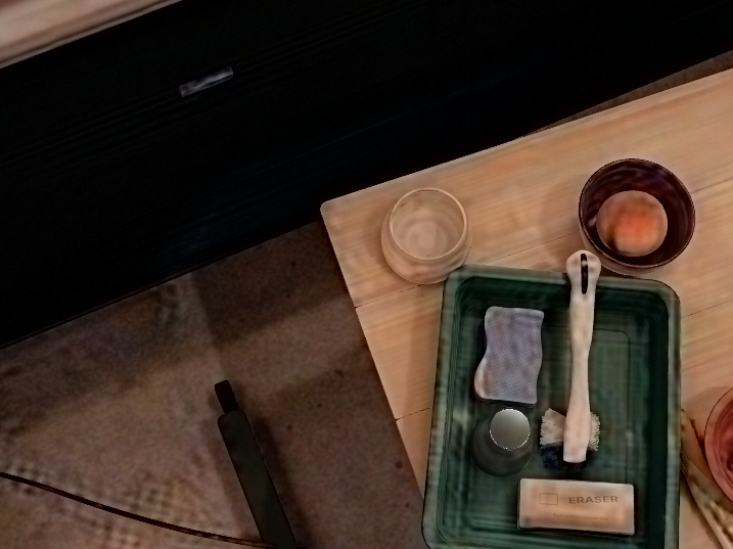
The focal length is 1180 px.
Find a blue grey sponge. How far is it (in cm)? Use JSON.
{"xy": [512, 349], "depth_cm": 140.2}
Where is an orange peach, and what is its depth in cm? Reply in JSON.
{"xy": [626, 230], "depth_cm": 140.8}
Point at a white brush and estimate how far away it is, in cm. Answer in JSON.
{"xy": [575, 438], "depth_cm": 135.2}
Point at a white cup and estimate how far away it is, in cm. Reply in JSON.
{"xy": [424, 218], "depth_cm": 149.3}
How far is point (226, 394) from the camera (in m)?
1.817
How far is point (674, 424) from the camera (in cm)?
134.2
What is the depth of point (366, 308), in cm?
145.4
